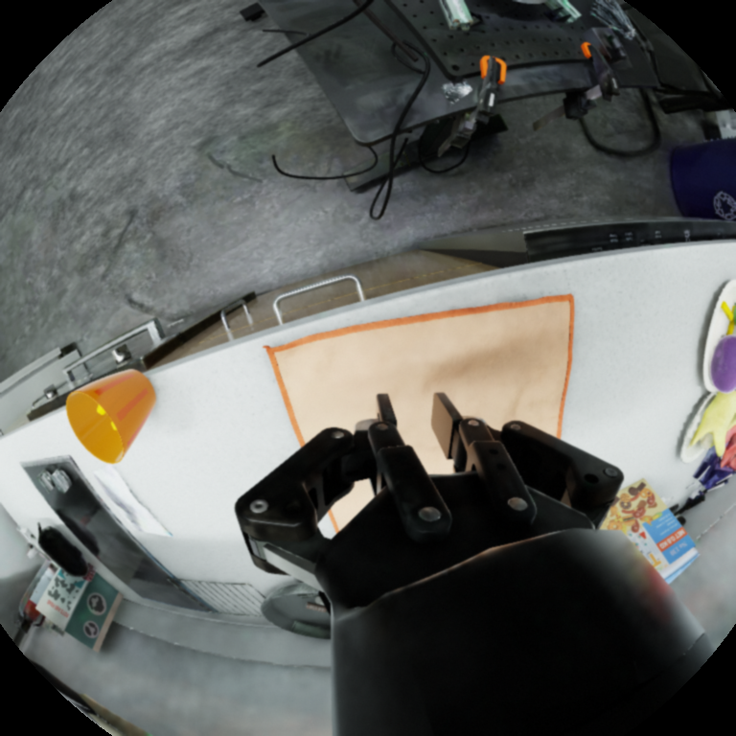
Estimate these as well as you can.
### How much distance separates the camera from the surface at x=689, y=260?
21.0 centimeters

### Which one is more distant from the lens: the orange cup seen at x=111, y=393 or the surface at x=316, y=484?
The orange cup seen at x=111, y=393

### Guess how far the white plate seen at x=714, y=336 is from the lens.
24.4 centimeters

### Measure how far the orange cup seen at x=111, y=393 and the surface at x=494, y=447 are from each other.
28.8 centimeters

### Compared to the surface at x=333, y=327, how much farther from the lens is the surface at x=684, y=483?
13.2 centimeters

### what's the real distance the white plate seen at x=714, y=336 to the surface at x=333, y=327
53.7 centimeters

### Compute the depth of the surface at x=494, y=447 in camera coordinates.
10.1 centimeters

